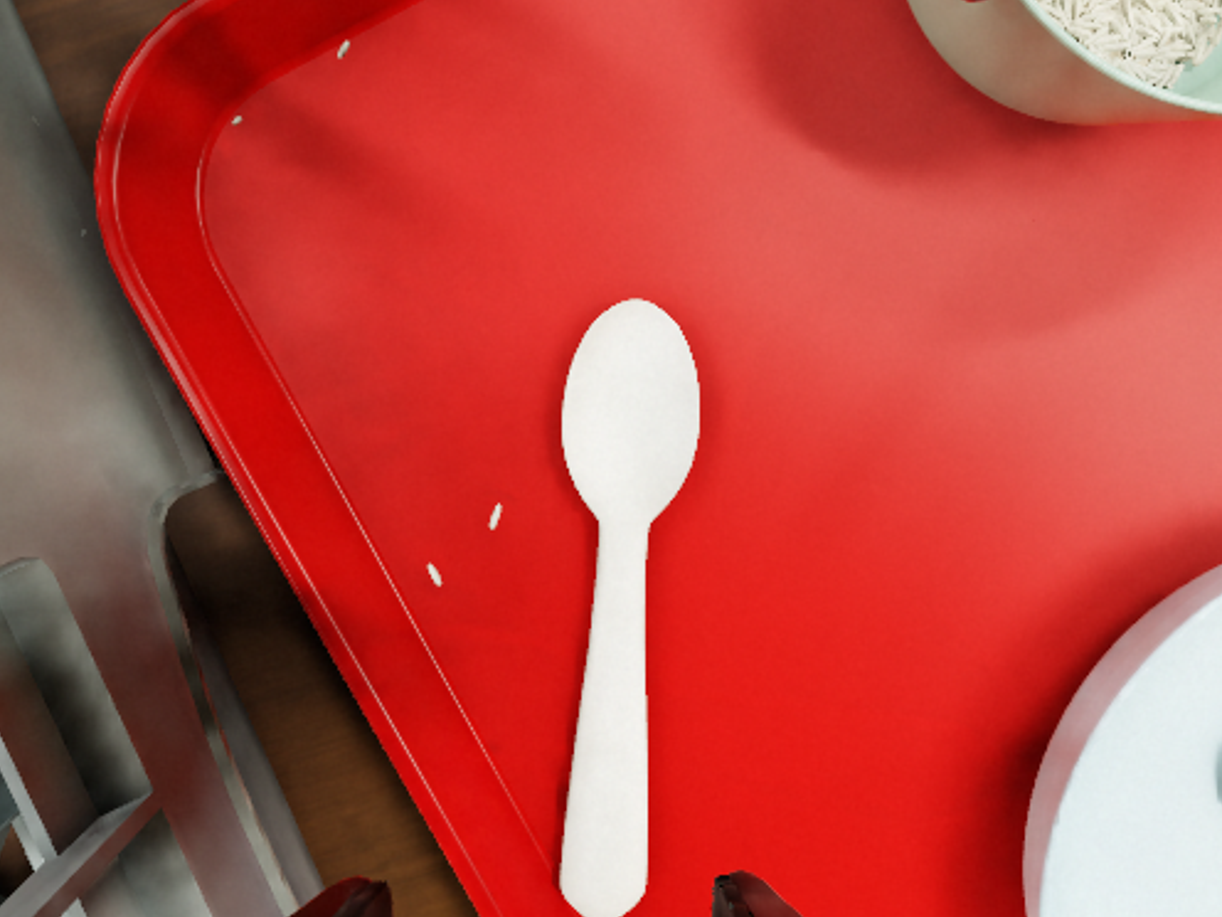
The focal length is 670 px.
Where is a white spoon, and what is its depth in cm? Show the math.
Position in the image: (654, 440)
Edge pixels: (628, 911), (631, 300)
Size in the image = √((631 - 628)² + (911 - 300)²) = 611 px
Real size ≈ 15.7 cm
Distance from the camera = focal length · real size / size in the image = 670 · 15.7 / 611 = 17.2 cm
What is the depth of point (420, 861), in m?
0.184
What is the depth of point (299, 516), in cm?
16.0
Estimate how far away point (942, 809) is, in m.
0.181
